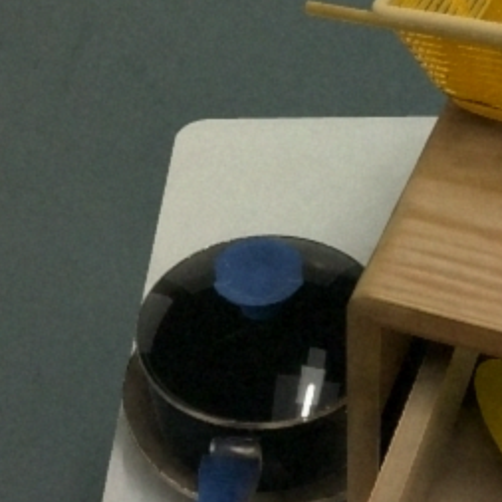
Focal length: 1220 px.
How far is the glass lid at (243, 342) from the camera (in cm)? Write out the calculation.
Physical span ≈ 12.8 cm
Edges: (232, 426), (258, 236)
Span in pixels = √((258 - 232)² + (426 - 236)²) = 192 px
Distance = focal length · physical span / span in pixels = 1220 · 12.8 / 192 = 81.3 cm
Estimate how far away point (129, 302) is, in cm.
204.4
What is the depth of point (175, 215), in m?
1.055
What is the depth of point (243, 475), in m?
0.736
